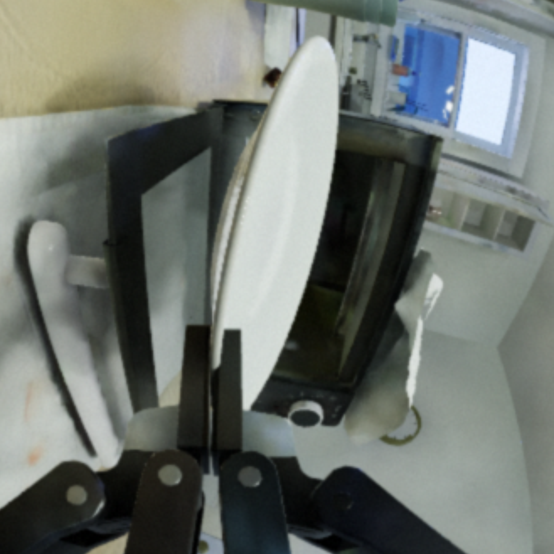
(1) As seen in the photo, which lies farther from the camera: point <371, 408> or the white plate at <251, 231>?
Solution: point <371, 408>
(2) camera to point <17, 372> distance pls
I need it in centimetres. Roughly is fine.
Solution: 13 centimetres
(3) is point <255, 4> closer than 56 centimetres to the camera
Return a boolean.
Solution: true
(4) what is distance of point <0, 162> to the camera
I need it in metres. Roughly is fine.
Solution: 0.10 metres
